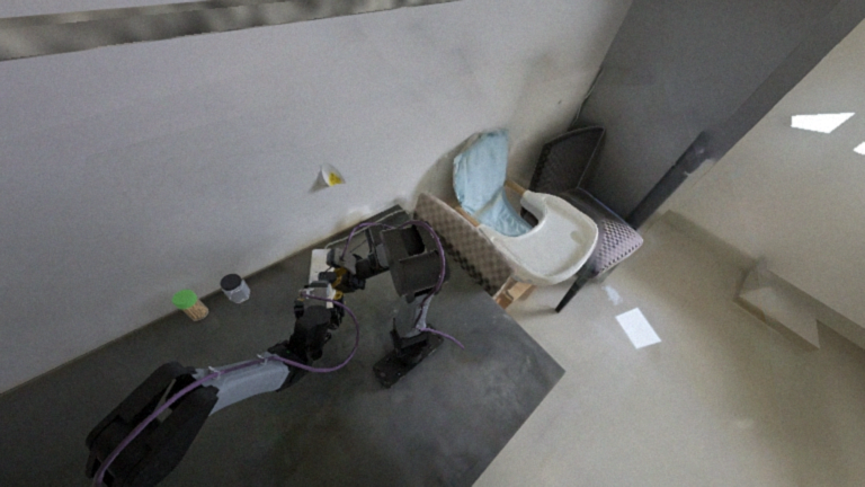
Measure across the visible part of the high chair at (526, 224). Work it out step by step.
Physical size ≈ 67.0 cm
Endpoints: (481, 131), (555, 284)
Size in the image = √((555 − 481)² + (284 − 131)²) = 170 px
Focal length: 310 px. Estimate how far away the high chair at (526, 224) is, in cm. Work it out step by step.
Depth = focal length × physical size ÷ size in the image = 310 × 67.0 ÷ 170 = 122.2 cm
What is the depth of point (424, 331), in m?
0.705
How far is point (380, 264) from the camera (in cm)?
73.3
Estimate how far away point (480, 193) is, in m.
1.373
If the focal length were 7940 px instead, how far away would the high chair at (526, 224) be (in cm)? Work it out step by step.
Depth = focal length × physical size ÷ size in the image = 7940 × 67.0 ÷ 170 = 3129.3 cm
